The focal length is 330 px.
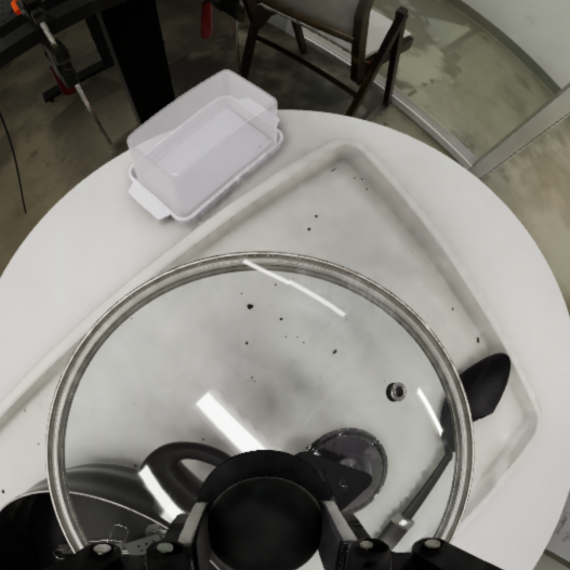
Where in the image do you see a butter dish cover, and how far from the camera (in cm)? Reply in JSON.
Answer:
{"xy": [175, 172], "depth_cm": 25.7}

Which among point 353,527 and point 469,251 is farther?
point 469,251

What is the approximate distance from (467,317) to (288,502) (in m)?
0.336

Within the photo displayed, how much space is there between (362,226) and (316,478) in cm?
28.2

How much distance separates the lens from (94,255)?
12.11 inches

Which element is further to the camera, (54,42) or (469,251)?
(469,251)

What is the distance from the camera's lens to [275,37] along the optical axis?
1.338 m

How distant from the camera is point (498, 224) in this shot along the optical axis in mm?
396

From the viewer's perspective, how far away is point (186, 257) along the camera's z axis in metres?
0.307

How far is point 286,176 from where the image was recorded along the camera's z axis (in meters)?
0.324

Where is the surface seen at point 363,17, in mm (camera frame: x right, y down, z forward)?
(202, -654, 617)

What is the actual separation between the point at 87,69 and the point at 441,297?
1.628 metres

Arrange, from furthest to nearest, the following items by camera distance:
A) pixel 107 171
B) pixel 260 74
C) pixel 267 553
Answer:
pixel 260 74 → pixel 107 171 → pixel 267 553

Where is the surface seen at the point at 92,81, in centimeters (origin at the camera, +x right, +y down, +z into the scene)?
(-83.2, -96.9, 114.9)

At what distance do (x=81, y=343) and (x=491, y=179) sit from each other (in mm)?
1713

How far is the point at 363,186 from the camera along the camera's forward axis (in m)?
0.367

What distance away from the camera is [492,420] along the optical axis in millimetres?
333

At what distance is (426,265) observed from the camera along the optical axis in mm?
358
